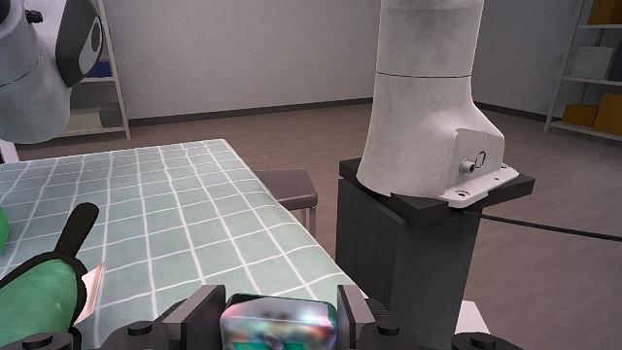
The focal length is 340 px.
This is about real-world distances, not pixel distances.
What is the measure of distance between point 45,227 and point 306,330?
39.4 centimetres

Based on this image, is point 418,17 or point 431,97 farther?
point 431,97

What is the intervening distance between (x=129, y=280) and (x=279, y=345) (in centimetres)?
23.8

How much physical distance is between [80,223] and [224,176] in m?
0.27

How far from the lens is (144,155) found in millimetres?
596

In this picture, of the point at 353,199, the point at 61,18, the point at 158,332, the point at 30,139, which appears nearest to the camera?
the point at 158,332

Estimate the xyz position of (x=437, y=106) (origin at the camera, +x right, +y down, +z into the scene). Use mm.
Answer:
(140, -76, 376)

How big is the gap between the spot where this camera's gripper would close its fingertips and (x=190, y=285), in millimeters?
204

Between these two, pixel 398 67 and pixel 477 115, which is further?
pixel 477 115

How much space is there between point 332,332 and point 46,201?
46.6cm

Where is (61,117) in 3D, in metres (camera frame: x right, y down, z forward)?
(-0.280, -0.065, 0.382)

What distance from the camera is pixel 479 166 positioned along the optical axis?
43.6 centimetres

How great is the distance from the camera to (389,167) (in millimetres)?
411

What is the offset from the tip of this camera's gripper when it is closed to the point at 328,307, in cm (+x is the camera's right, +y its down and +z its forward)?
(1.7, -0.2, 0.6)

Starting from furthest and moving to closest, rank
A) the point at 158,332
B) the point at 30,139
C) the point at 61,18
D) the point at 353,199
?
the point at 353,199 → the point at 30,139 → the point at 61,18 → the point at 158,332

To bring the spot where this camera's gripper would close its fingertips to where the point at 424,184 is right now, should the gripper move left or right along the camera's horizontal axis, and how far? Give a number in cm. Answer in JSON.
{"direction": "right", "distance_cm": 14.2}

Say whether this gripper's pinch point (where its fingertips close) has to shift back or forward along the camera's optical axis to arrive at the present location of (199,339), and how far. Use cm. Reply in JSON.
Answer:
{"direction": "back", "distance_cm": 2.2}

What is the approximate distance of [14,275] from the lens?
0.21 meters

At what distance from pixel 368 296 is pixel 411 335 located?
17.03 inches

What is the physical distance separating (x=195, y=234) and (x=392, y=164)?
0.777 ft

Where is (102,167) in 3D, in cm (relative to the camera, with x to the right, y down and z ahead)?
(-33.0, -1.2, 53.8)

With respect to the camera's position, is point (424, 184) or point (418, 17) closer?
point (418, 17)

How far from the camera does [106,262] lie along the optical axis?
320 mm

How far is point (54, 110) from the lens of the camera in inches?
14.22

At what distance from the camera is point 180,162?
56.1 cm

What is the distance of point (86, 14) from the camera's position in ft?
1.20

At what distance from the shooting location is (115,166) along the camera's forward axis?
54.3 centimetres
